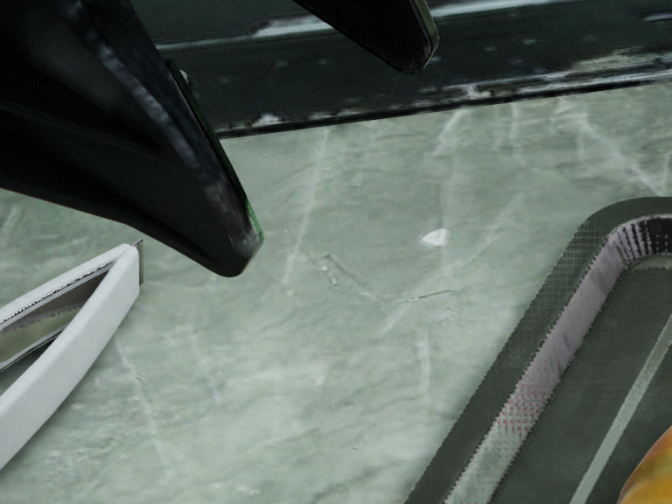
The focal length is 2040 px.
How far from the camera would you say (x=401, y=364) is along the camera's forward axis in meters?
0.662

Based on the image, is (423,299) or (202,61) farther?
(202,61)

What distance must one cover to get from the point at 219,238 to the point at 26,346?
8.87 inches

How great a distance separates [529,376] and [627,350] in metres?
0.043

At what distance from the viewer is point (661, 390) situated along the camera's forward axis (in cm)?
65.1

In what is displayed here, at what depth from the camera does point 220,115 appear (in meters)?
0.764

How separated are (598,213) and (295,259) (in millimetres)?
106

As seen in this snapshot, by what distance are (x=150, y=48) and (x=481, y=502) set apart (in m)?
0.237

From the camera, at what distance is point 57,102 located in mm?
433

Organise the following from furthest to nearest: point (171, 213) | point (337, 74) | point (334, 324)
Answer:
point (337, 74)
point (334, 324)
point (171, 213)

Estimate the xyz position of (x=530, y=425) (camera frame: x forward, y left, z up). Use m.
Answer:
(0.638, -0.061, -0.054)

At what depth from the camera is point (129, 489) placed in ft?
2.021

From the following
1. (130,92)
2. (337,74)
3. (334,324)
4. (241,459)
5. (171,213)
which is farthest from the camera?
(337,74)

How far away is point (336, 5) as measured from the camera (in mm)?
507

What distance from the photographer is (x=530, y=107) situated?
2.552ft

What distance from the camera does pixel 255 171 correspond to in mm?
742

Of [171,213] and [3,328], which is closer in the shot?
[171,213]

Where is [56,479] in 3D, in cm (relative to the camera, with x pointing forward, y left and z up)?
(61.8, 8.5, -6.9)

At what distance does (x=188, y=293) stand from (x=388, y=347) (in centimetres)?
7.2

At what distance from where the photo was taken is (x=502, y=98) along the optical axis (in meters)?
0.777

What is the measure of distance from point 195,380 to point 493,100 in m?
0.189

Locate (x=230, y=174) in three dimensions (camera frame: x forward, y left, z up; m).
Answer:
(0.438, 0.023, 0.017)

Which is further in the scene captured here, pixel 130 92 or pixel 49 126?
pixel 49 126
